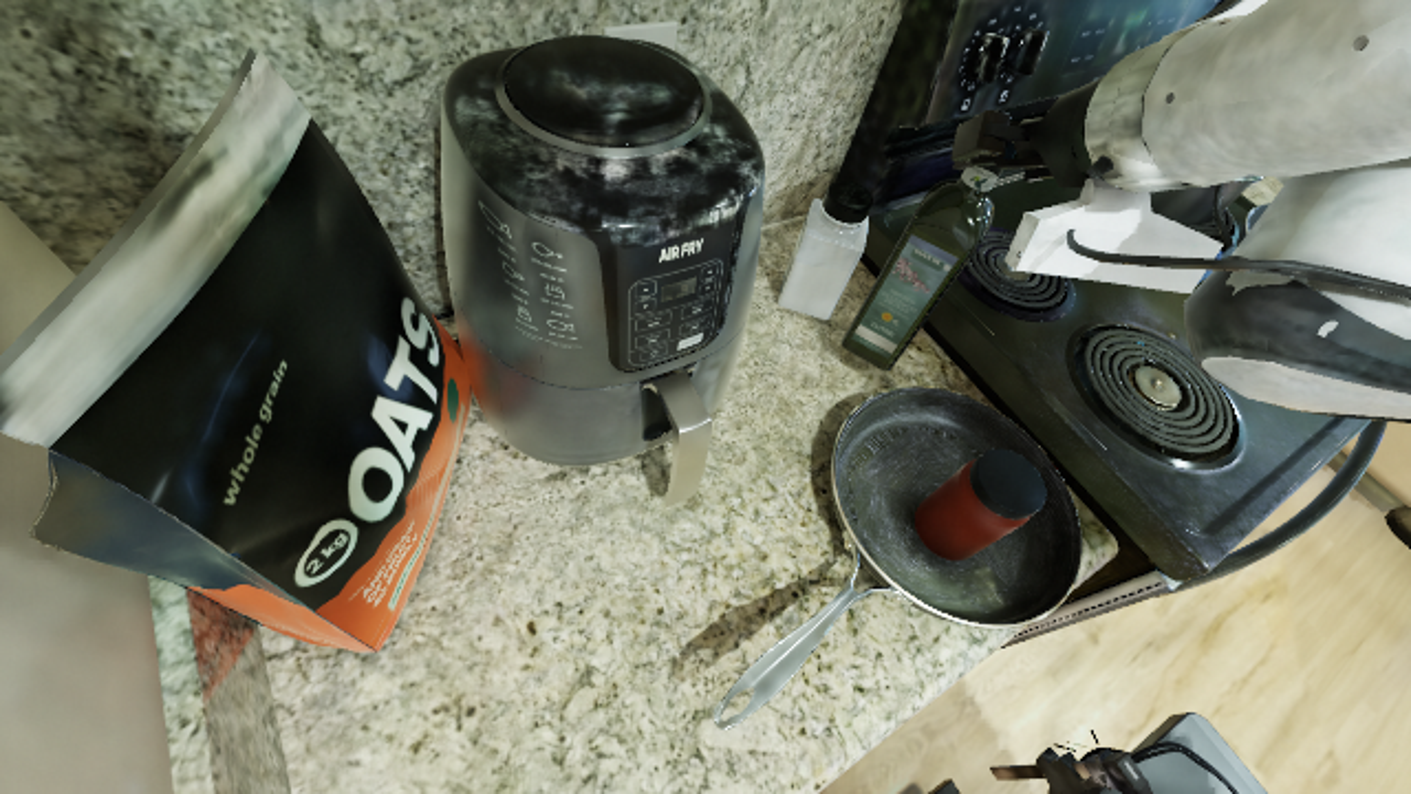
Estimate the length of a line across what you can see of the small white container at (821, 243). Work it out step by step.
Physical size ≈ 7.6 cm
Opposite edges: (793, 250), (852, 272)
Size in the image = √((852 - 793)² + (272 - 250)²) = 63 px
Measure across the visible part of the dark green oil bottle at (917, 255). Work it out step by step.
Physical size ≈ 7.1 cm
Opposite edges: (897, 242), (954, 280)
Size in the image = √((954 - 897)² + (280 - 242)²) = 69 px
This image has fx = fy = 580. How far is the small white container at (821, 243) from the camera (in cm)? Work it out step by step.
Distance = focal length · physical size / size in the image = 580 · 7.6 / 63 = 70.0 cm
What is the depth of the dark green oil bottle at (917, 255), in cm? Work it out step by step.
Distance = focal length · physical size / size in the image = 580 · 7.1 / 69 = 59.7 cm
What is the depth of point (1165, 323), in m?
0.82
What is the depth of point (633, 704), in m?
0.49
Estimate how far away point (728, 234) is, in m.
0.40
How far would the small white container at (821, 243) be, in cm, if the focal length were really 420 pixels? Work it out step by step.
Distance = focal length · physical size / size in the image = 420 · 7.6 / 63 = 50.7 cm
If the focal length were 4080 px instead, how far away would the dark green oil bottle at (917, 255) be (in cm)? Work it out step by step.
Distance = focal length · physical size / size in the image = 4080 · 7.1 / 69 = 419.8 cm
